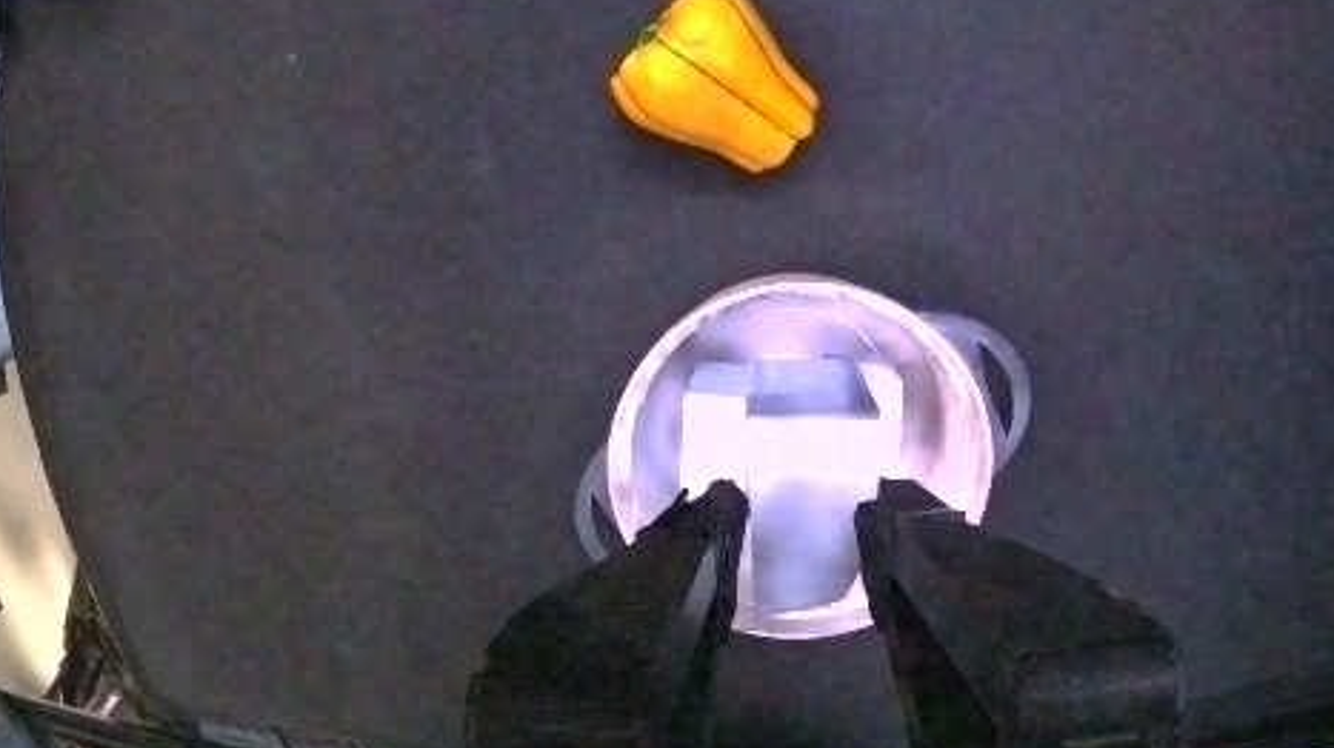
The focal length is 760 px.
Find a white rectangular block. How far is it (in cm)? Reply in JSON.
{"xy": [806, 415], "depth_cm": 12.1}
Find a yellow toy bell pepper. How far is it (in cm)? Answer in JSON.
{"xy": [712, 121], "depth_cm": 20.2}
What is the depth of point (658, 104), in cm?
19.4
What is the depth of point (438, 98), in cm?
22.9
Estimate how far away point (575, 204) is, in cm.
24.7
